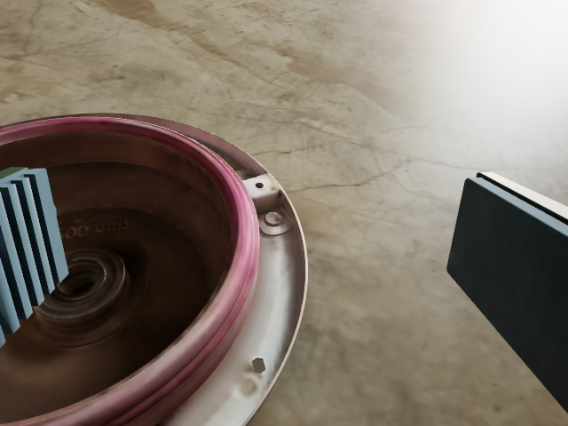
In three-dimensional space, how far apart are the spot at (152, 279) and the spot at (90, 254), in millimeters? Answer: roughly 29 millimeters
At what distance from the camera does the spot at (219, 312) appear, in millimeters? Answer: roughly 122 millimeters
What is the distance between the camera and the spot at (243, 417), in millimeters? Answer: roughly 119 millimeters
